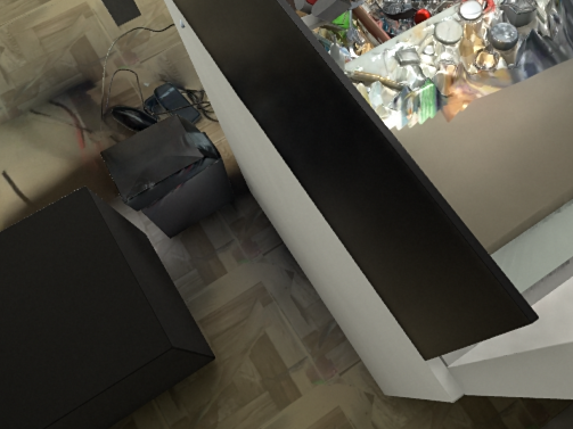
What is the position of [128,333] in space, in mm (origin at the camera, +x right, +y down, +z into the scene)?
(-363, 281, 1123)

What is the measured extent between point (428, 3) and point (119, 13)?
50.9 centimetres

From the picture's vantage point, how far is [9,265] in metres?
1.219

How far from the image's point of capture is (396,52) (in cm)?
69.0

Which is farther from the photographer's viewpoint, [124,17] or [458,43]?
[458,43]

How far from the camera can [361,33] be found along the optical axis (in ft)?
2.694

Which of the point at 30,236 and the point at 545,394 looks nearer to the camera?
the point at 545,394

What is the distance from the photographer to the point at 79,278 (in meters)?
1.187

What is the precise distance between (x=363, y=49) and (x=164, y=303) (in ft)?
2.781

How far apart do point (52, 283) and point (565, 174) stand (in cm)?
113.1

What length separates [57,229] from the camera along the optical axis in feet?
4.071

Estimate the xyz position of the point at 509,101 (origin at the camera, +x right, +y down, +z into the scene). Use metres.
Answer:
(0.321, -0.162, 0.641)

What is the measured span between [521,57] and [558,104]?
0.092m

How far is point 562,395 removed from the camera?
0.280 metres

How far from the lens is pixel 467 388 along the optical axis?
49.3 centimetres

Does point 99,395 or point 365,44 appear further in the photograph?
point 99,395

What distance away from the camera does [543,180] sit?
1.942 ft
